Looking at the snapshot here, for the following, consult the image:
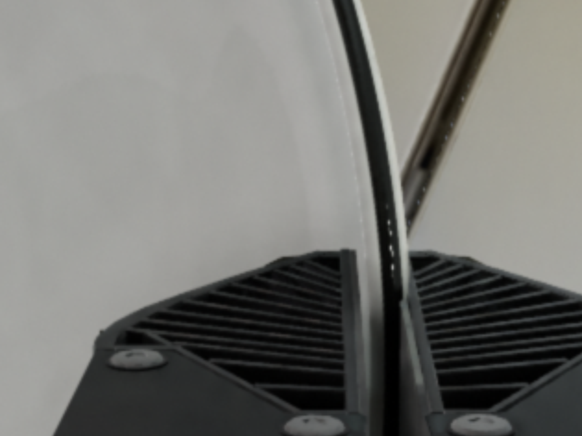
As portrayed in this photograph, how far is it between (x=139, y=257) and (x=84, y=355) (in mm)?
20

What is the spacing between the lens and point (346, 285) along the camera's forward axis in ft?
0.565

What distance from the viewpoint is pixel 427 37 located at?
1.271m

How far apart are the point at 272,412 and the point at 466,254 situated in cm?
120.5

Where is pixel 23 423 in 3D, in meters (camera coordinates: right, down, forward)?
(-0.040, 0.031, 0.251)

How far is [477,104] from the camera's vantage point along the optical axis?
1.282 meters

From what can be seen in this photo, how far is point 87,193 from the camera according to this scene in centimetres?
23.5

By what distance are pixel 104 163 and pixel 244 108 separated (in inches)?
1.13

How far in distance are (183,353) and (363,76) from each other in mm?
35

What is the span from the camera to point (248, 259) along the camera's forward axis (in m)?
0.215

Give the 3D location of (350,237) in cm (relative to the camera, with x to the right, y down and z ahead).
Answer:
(0.7, 0.2, 19.7)

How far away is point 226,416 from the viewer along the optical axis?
0.429 ft

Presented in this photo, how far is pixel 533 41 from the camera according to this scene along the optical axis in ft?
4.127

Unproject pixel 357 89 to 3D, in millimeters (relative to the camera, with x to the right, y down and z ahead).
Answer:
(7, -13, 166)

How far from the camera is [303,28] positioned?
198mm

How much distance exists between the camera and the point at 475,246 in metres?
1.325
